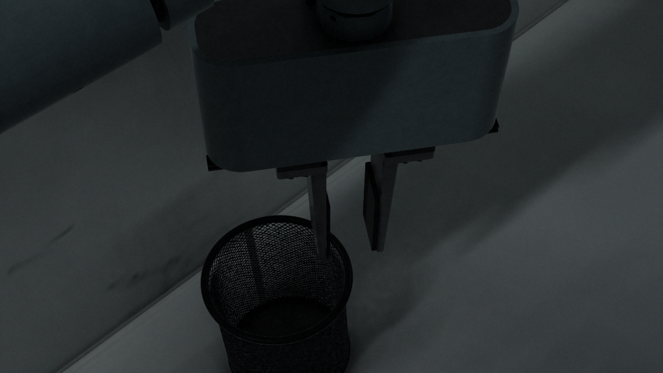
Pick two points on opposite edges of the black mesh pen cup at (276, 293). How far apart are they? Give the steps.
True span ≈ 9.1 cm
Endpoints: (202, 293), (350, 293)
Span in pixels = 350 - 202 = 148 px
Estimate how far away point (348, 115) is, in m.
0.590
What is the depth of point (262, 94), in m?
0.565
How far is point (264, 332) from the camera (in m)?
0.823
